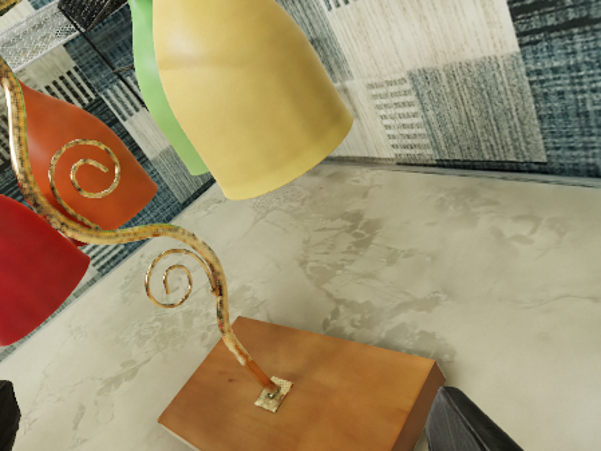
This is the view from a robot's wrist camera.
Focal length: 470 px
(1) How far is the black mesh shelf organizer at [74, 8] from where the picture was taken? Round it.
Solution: It's roughly 25 inches from the lens.
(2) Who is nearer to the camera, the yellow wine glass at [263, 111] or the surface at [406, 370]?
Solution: The yellow wine glass at [263, 111], it seems.
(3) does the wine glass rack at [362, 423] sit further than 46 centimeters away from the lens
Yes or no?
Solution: No.
